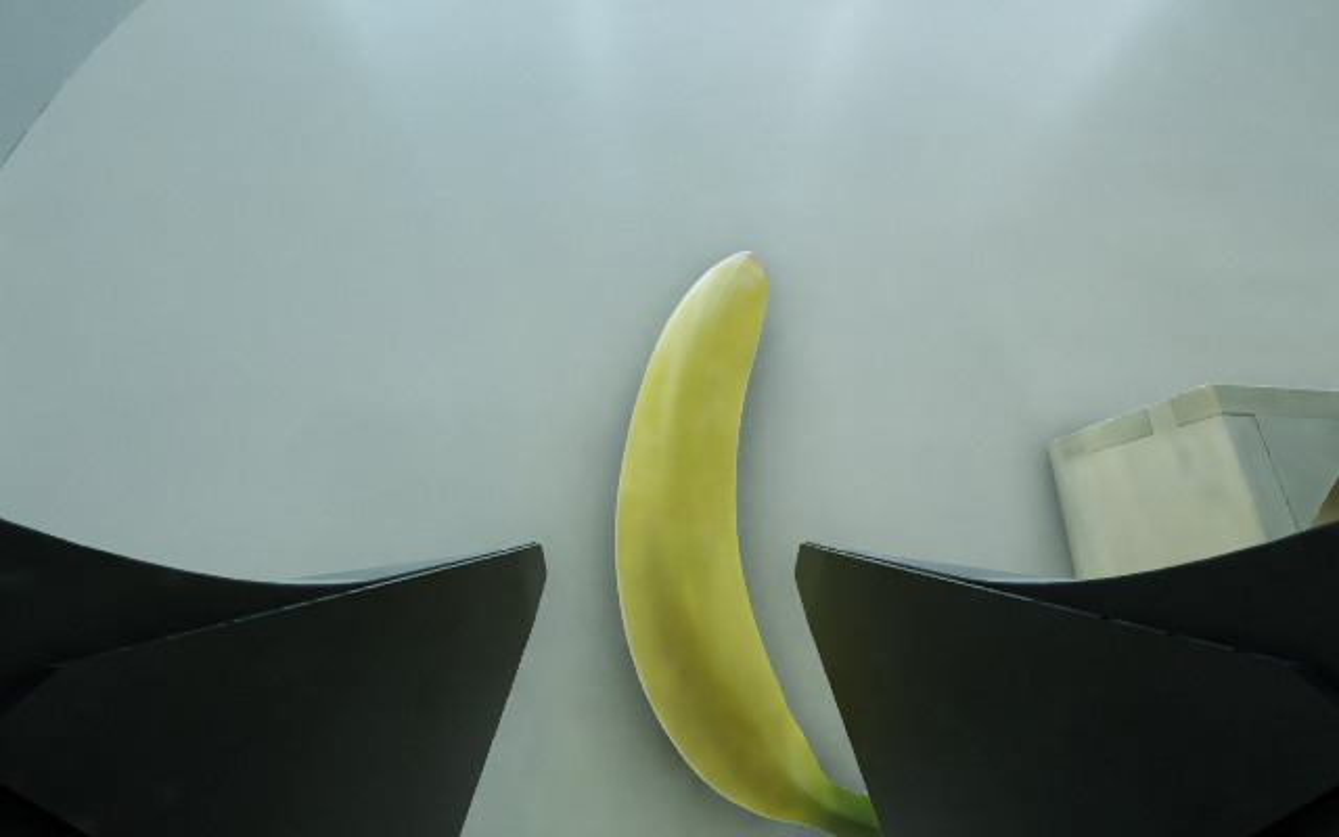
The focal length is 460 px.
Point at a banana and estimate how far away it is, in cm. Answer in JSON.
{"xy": [689, 513], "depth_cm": 12.2}
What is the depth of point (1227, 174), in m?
0.215
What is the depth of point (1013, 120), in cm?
22.6
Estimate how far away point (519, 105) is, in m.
0.229
